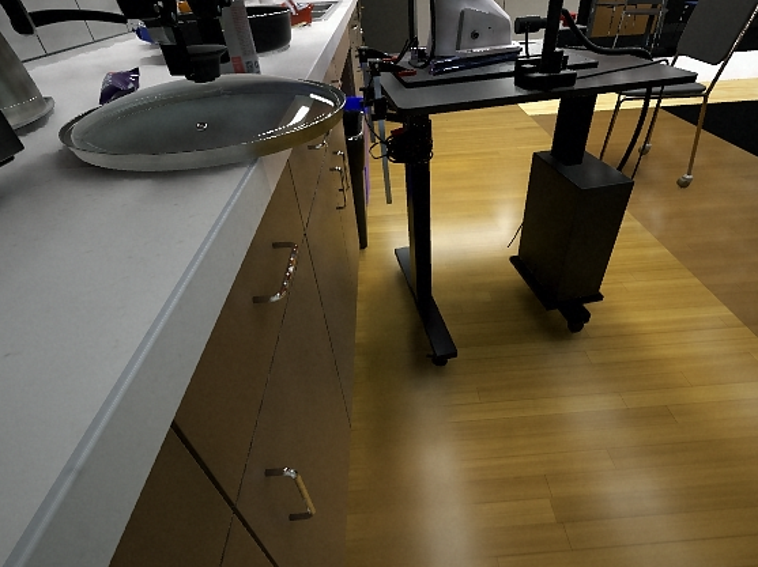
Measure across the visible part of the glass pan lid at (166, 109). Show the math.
Actual span ≈ 27.8 cm
Edges: (66, 122), (338, 88)
Apparent span = √((338 - 66)² + (122 - 88)²) = 274 px
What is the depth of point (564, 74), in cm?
79.5
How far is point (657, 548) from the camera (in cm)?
87.6
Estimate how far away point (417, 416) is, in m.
1.158
